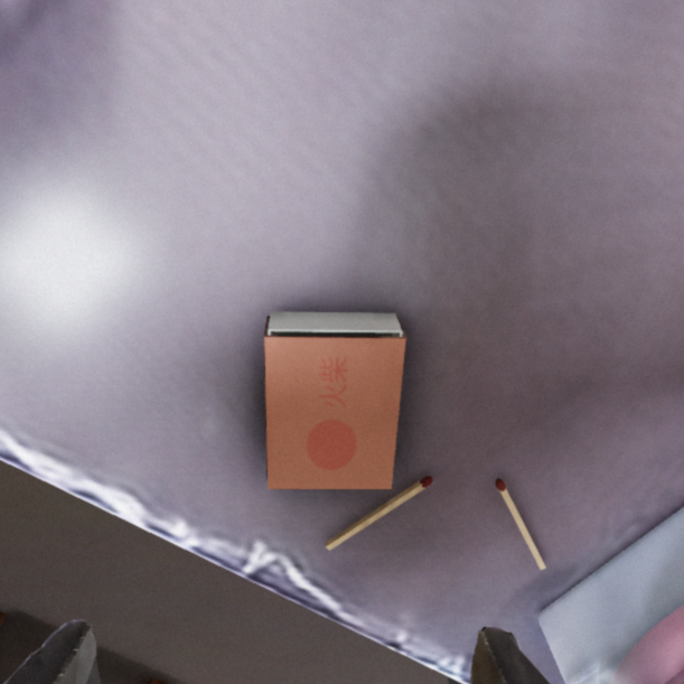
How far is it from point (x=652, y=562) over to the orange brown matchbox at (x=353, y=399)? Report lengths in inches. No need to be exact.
Taking depth into account, point (x=652, y=562) and the orange brown matchbox at (x=353, y=399) are 5 inches apart.
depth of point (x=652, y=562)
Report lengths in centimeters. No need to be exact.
The depth of point (x=652, y=562) is 18 centimeters.
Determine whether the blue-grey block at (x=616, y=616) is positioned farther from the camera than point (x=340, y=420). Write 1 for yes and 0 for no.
1
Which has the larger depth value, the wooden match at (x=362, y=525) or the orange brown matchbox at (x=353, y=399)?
Depth comparison of the wooden match at (x=362, y=525) and the orange brown matchbox at (x=353, y=399): the farther is the wooden match.
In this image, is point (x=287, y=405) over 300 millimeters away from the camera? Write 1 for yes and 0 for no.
0
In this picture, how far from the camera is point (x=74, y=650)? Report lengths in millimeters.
The camera sees point (x=74, y=650) at a depth of 79 millimeters.
